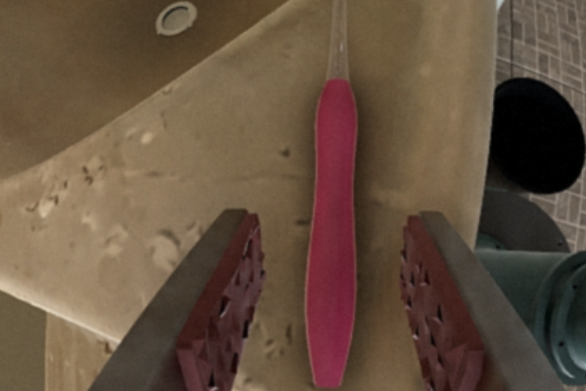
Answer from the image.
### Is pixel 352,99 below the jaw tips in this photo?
No.

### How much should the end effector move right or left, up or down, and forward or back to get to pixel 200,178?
4.4cm left, 0.3cm up, 4.5cm forward.

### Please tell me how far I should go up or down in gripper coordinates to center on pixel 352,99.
2.8cm up.

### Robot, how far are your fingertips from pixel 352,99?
5.7cm.

